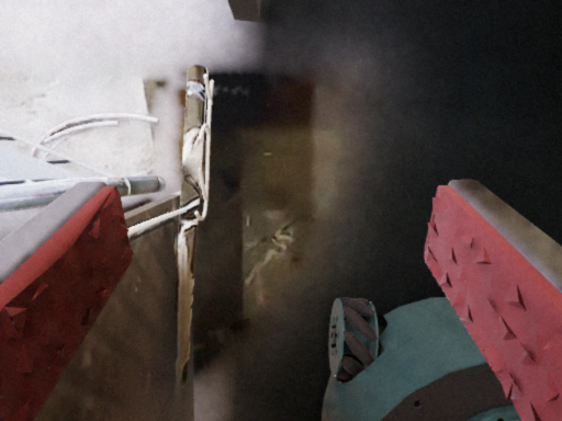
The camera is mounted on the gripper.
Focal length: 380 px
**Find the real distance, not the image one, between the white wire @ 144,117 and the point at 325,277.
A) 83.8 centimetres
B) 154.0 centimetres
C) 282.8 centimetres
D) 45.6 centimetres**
D

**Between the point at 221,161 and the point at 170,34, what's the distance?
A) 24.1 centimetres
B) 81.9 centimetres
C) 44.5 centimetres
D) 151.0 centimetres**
A

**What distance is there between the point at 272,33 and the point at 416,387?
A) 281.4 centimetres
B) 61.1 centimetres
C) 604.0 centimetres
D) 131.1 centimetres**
B

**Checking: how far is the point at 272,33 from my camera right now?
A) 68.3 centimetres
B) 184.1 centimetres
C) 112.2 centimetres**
A

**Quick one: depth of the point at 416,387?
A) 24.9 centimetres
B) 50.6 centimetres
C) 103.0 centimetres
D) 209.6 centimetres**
B

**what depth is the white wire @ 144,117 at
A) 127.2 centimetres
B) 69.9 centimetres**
B

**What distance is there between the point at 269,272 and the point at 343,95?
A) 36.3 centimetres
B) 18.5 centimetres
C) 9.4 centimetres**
A

